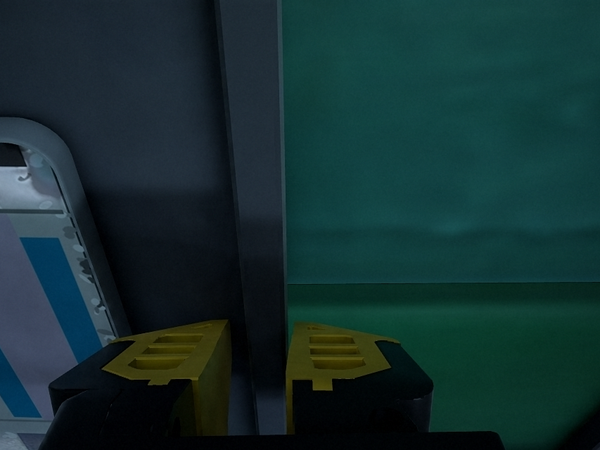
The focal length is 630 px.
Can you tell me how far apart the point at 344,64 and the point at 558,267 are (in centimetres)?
11.8

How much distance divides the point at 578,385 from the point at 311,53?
0.668ft

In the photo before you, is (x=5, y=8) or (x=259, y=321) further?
(x=259, y=321)

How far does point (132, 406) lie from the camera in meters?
0.100

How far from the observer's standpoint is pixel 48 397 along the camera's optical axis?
0.196m

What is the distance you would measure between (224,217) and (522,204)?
115mm

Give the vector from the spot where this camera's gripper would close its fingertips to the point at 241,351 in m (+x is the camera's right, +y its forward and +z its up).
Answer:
(-0.007, 0.006, -0.003)

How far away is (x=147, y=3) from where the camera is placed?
110 mm

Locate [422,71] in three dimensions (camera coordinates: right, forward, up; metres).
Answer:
(0.035, 0.180, 0.044)

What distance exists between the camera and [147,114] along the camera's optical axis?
0.127m

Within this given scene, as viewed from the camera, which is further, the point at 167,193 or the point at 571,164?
the point at 571,164

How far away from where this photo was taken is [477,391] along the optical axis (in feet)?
0.938

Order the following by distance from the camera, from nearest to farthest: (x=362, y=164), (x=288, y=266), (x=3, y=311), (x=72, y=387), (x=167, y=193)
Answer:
(x=72, y=387), (x=167, y=193), (x=3, y=311), (x=362, y=164), (x=288, y=266)

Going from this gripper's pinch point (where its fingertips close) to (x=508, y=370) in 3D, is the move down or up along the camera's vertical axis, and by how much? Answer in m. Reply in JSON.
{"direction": "down", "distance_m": 0.030}

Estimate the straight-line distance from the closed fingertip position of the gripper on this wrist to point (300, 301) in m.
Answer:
0.066

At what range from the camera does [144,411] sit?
99 mm

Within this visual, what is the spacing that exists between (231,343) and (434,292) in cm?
9.6

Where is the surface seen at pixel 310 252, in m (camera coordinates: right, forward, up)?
(0.004, 0.227, -0.010)

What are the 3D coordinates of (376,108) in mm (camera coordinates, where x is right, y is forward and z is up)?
(23, 188, 35)

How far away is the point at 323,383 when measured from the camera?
112 mm

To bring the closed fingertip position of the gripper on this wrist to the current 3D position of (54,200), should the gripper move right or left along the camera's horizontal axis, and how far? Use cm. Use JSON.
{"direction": "left", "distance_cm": 4.3}

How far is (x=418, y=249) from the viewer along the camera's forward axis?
8.92 inches

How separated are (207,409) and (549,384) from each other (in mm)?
209

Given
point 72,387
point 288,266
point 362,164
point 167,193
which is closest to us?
point 72,387

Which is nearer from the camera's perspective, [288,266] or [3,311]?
[3,311]

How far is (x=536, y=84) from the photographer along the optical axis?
0.600ft

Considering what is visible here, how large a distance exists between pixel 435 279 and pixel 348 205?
0.165ft
